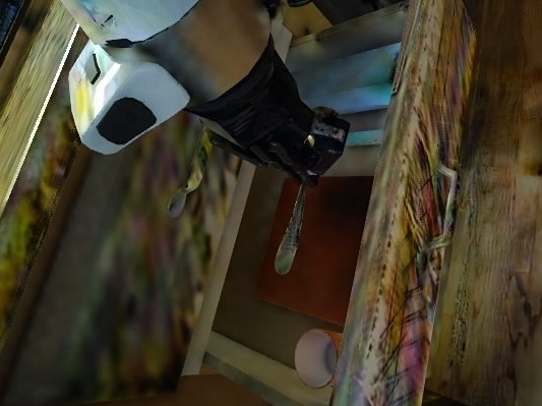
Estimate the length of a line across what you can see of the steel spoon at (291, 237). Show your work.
Physical size ~ 8.0 cm
Edge pixels: (279, 273), (305, 196)
Size in pixels = sqrt((305 - 279)**2 + (273 - 196)**2) = 81 px
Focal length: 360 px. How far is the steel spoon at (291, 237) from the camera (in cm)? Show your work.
Depth = focal length * physical size / size in pixels = 360 * 8.0 / 81 = 35.6 cm
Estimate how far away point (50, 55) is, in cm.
31.3
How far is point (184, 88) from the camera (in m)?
0.193
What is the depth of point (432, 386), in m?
0.888
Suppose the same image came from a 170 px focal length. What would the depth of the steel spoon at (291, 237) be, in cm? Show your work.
Depth = focal length * physical size / size in pixels = 170 * 8.0 / 81 = 16.8 cm
